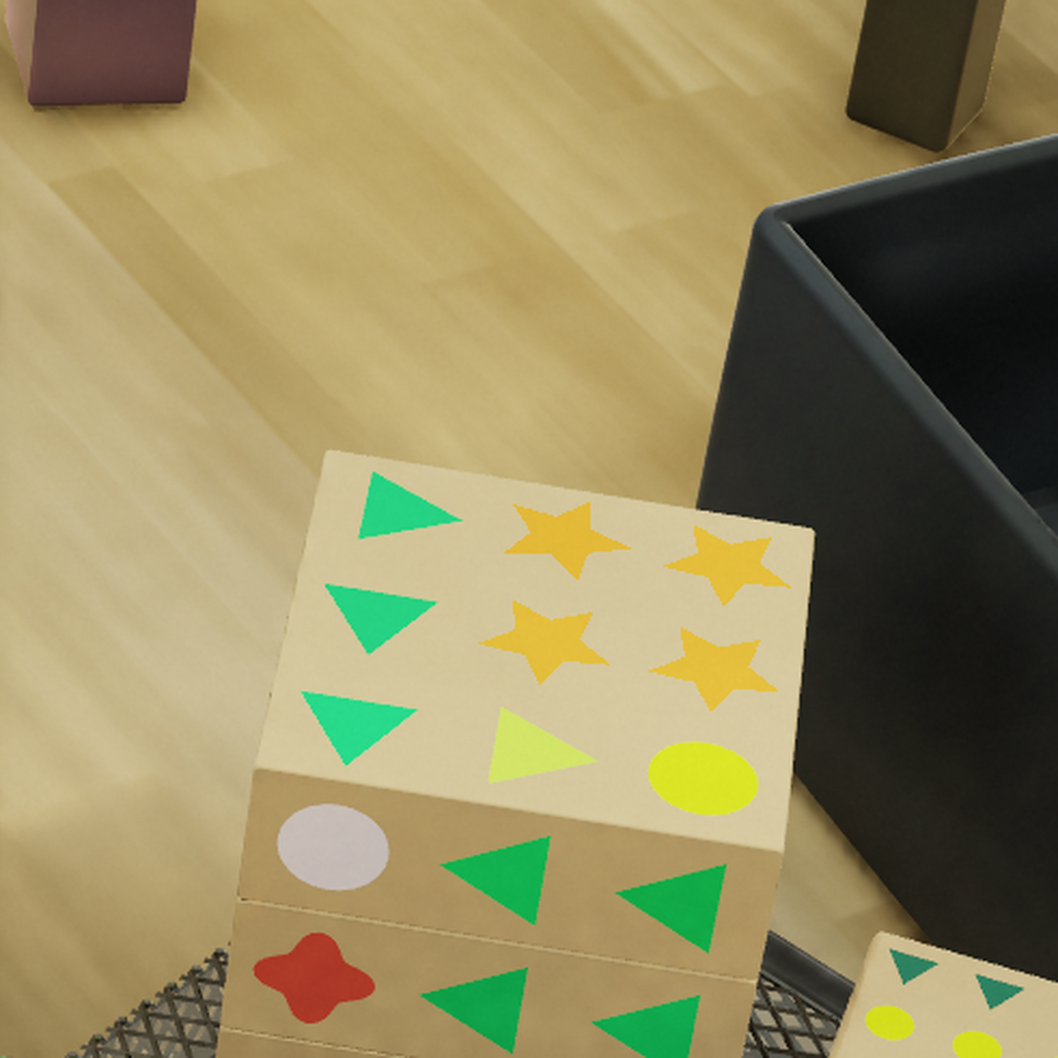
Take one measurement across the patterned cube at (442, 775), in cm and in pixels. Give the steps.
True span ≈ 5.5 cm
Edge pixels: (256, 751), (786, 821)
Span in pixels = √((786 - 256)² + (821 - 751)²) = 535 px
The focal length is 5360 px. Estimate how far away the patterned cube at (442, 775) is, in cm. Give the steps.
Distance = focal length · true span / span in pixels = 5360 · 5.5 / 535 = 55.1 cm
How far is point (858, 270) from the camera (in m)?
0.740
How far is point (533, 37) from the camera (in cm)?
89.0
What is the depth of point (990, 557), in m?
0.689
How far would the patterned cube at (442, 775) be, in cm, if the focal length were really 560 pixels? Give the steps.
Distance = focal length · true span / span in pixels = 560 · 5.5 / 535 = 5.8 cm
